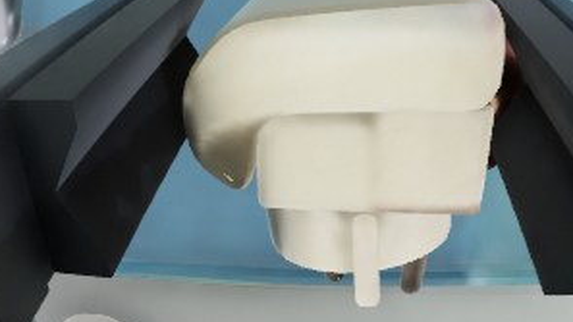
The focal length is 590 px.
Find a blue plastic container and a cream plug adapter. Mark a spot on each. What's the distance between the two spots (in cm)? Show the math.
Blue plastic container: pixel (315, 278), depth: about 16.5 cm
Cream plug adapter: pixel (404, 60), depth: about 8.2 cm
Offset in the image plane: about 5.1 cm
Depth offset = 16.5 - 8.2 = 8.3 cm
Total distance = sqrt(offset in the image plane^2 + depth offset^2) = sqrt(5.1^2 + 8.3^2) = 9.7 cm
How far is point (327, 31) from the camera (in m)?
0.081
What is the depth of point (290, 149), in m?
0.090
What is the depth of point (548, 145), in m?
0.073
